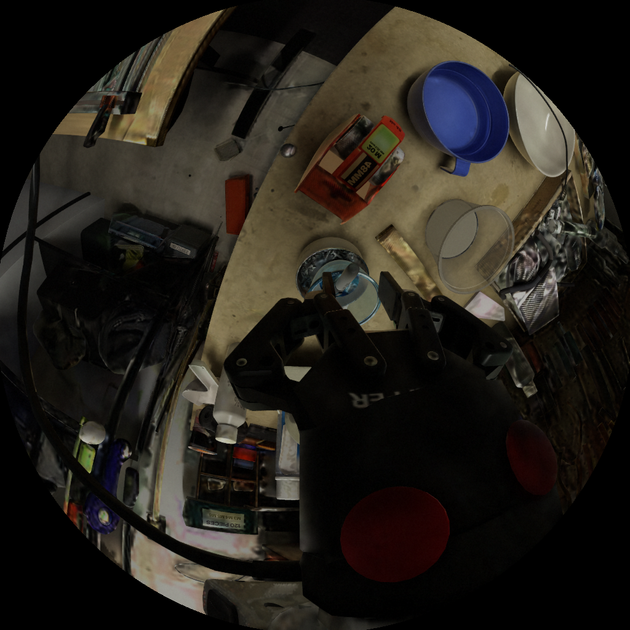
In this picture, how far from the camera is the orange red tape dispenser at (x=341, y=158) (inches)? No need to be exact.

Estimated at 6 inches.

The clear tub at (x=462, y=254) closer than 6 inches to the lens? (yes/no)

no

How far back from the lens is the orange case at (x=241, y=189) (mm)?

897 millimeters, roughly.

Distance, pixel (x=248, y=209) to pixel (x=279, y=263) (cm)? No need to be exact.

My estimate is 97 centimeters.

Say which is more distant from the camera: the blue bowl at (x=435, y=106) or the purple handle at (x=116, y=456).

the purple handle

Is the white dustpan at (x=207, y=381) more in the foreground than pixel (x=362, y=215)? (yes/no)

no

